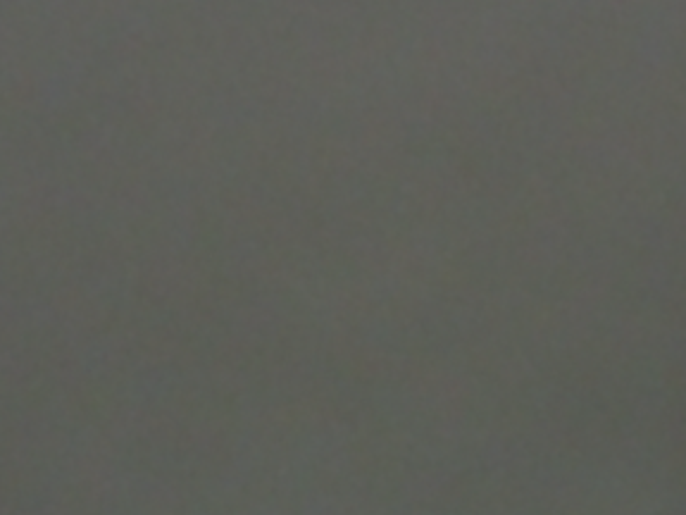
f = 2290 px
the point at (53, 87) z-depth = 2.00 m.
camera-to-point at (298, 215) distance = 2.05 m.
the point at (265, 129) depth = 2.02 m.
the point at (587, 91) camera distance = 1.99 m.
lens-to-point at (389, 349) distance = 2.12 m.
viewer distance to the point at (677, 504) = 2.19 m.
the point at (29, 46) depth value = 1.98 m.
